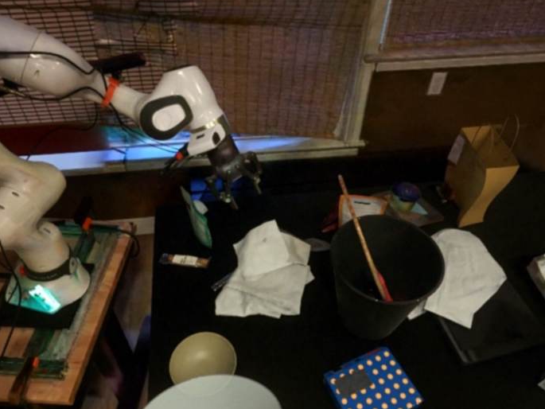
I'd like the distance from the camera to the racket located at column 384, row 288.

4 feet.

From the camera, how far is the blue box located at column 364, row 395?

3 feet.

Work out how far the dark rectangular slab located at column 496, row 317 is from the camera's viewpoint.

4 feet.

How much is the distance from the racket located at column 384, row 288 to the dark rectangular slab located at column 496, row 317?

1 foot.

